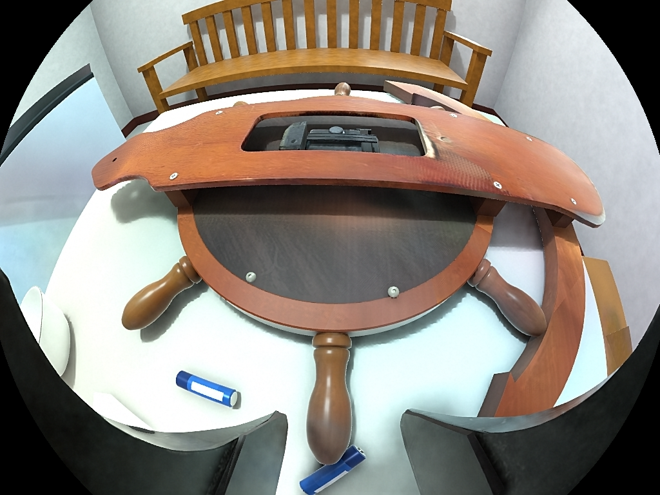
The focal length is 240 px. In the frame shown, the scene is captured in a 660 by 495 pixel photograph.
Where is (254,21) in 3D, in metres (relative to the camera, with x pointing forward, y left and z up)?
(1.040, 0.520, 1.565)

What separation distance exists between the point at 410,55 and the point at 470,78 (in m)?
0.53

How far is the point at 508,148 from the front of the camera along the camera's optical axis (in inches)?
7.76

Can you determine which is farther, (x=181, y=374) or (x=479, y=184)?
(x=479, y=184)

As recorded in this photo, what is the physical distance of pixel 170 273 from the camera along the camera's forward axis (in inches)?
6.49

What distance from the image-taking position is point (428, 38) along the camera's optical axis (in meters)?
1.07

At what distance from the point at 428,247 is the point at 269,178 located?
0.13 meters

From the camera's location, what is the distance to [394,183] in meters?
0.16

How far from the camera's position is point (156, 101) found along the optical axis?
3.322ft

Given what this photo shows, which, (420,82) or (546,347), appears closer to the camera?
(546,347)

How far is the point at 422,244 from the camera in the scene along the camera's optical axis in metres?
0.17

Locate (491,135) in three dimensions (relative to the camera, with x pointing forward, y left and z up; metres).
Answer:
(0.208, -0.188, 0.130)

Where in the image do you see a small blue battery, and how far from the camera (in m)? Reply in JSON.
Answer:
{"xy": [308, 486], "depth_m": 0.096}

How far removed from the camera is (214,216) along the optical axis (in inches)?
7.56

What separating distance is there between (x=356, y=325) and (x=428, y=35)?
6.135 ft

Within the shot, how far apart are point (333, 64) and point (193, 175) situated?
1126 mm

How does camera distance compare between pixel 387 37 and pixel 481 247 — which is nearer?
pixel 481 247

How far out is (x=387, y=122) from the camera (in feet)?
0.88
